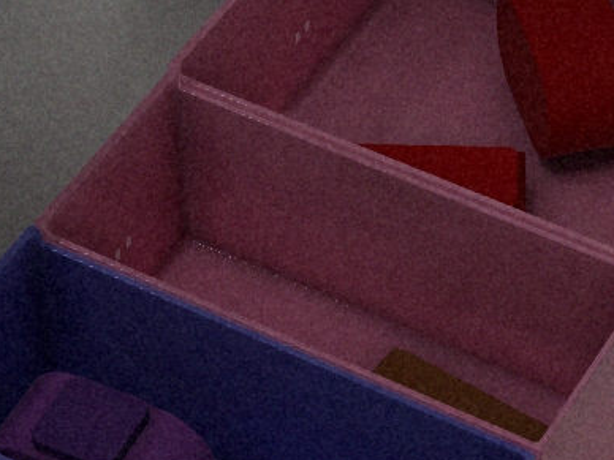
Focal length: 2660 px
The red toy brick at [576, 98] is at a depth of 85.9 centimeters.
The real-world distance between the red toy brick at [576, 98] and the small pink container at [565, 346] is approximately 9.6 centimeters.
Seen from the camera, the small pink container at [565, 346] lies at a depth of 80.4 centimeters.
A straight line from the point at [244, 451] to the point at [78, 345] would be 6.0 centimeters long.
